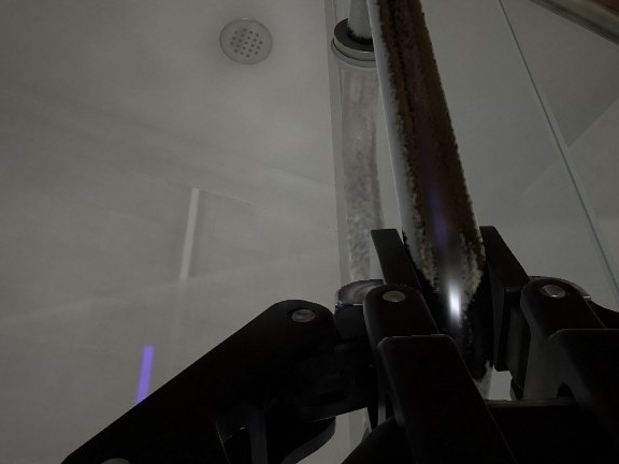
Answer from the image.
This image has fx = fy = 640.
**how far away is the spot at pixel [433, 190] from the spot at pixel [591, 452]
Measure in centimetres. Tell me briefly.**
7.8 cm

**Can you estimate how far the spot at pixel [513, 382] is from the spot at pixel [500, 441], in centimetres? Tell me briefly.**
~6.0 cm

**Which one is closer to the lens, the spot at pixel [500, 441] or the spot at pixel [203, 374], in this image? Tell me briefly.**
That's the spot at pixel [500, 441].

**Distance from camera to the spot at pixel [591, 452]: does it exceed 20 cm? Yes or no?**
No

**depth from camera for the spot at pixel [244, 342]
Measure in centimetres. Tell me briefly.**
Roughly 11.1 cm.

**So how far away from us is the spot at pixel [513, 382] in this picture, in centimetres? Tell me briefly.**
Maybe 13.5 cm.

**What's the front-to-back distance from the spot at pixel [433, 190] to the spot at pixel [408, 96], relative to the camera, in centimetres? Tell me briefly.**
The spot at pixel [408, 96] is 2.4 cm farther back.

